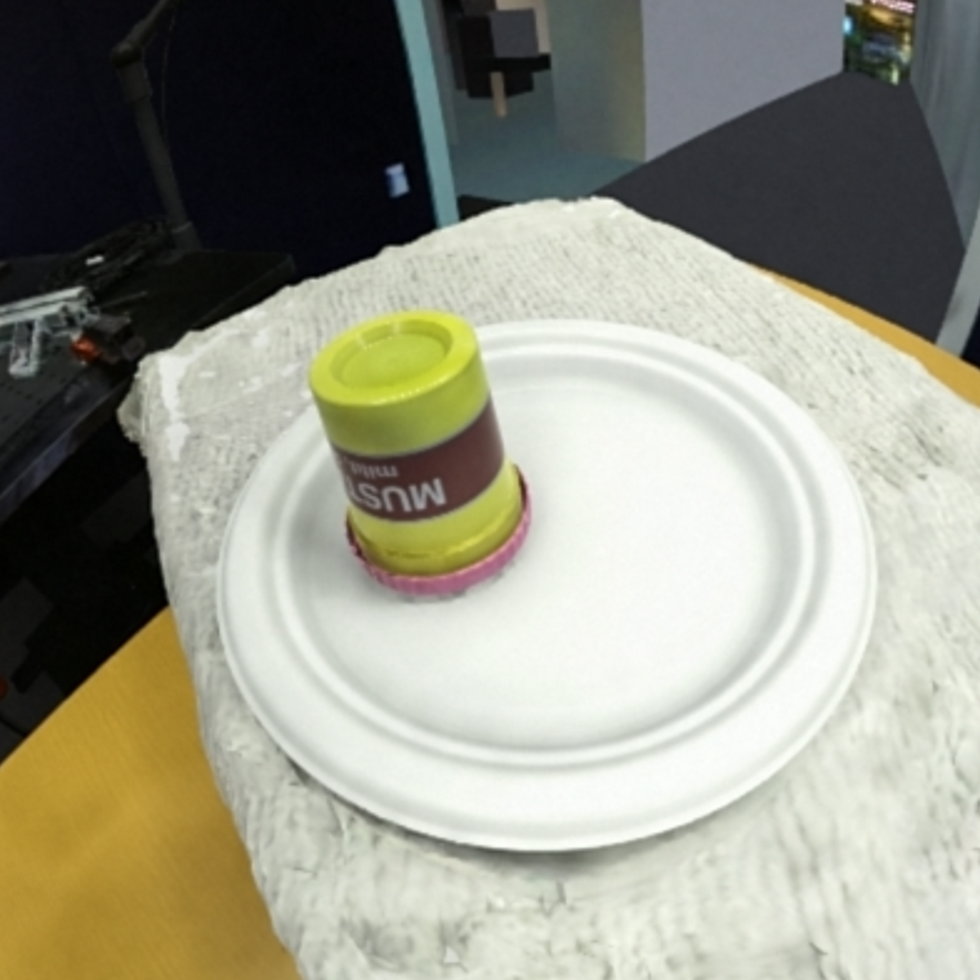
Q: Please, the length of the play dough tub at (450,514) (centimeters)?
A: 6.4cm.
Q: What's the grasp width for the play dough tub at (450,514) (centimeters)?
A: 3.8cm.
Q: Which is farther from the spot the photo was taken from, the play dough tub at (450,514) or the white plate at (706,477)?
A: The white plate.
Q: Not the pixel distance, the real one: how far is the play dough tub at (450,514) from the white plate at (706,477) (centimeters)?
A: 8.0cm.
